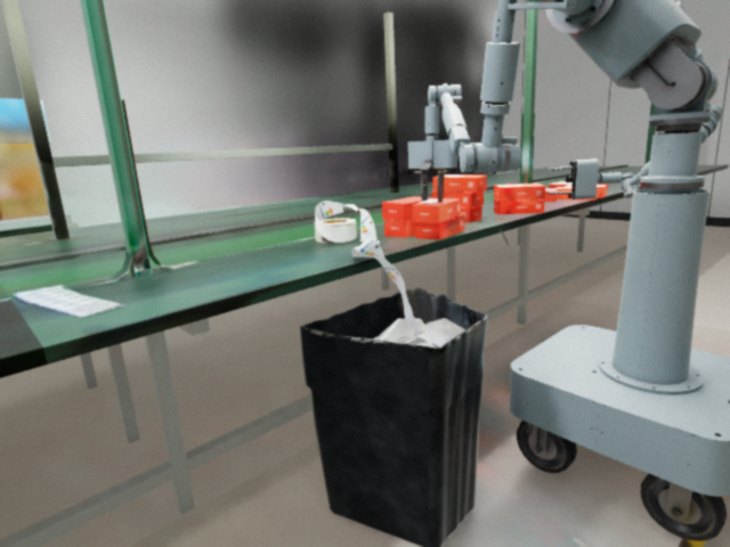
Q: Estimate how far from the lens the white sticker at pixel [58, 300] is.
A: roughly 98.3 centimetres
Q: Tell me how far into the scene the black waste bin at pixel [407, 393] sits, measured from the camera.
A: roughly 106.3 centimetres
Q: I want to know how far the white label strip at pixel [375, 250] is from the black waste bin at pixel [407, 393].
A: roughly 36.1 centimetres
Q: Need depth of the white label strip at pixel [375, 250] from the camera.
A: roughly 116.7 centimetres
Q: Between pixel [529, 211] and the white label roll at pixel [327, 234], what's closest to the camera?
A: the white label roll at pixel [327, 234]
